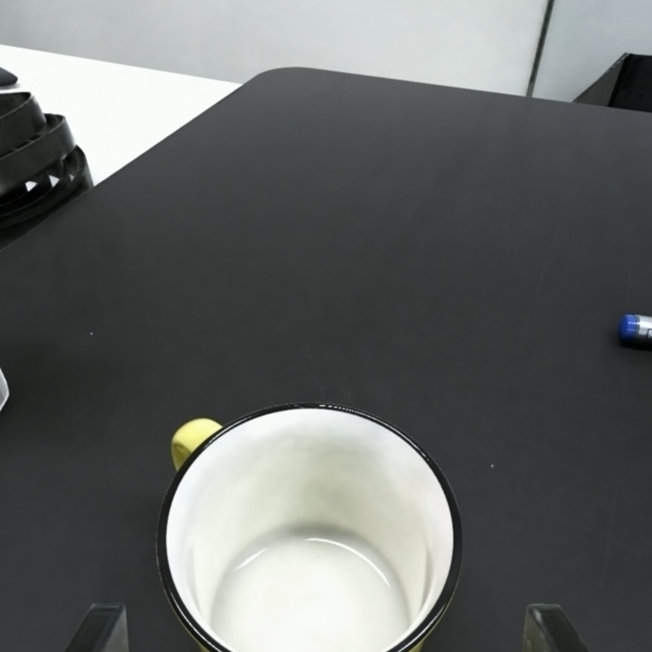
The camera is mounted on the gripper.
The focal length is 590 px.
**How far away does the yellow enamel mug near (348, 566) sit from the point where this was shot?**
Approximately 25.4 cm.

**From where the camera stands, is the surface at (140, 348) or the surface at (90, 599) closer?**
The surface at (90, 599) is nearer.

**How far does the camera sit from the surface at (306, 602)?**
Roughly 24.0 cm.

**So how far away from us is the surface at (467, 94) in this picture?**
The depth is 71.7 cm.

